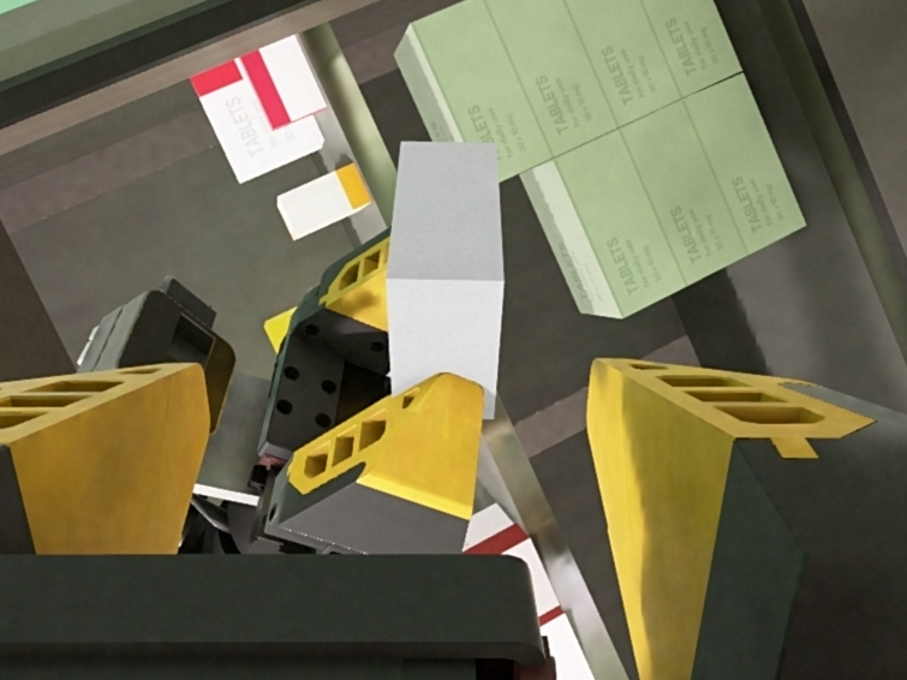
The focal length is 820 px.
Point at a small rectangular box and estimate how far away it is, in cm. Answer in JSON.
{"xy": [433, 182], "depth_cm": 24.1}
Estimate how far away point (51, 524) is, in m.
0.093
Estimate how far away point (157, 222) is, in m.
0.915
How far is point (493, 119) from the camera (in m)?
0.654
